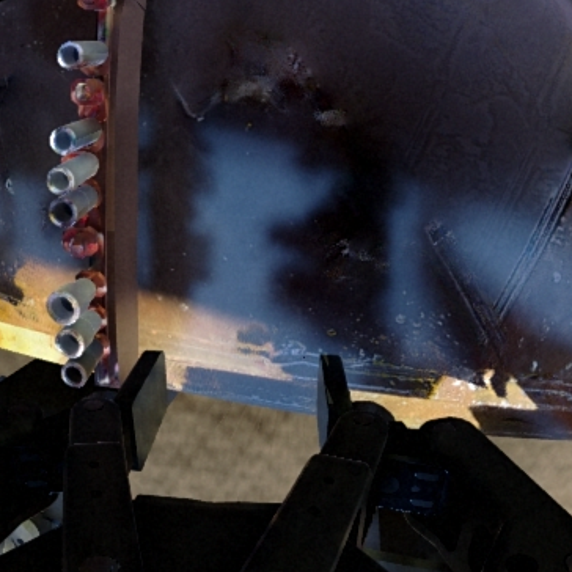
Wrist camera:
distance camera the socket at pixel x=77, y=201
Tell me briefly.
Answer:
Estimated at 0.208m.
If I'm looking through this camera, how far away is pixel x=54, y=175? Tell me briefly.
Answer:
Estimated at 0.203m.
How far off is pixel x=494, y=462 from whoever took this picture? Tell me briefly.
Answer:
Roughly 0.097m.
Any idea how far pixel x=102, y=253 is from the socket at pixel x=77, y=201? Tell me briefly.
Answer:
They're about 0.049m apart.
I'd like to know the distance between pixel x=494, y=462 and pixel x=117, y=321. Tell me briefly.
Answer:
Approximately 0.216m.
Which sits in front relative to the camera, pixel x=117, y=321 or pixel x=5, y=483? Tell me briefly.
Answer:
Looks like pixel x=5, y=483.
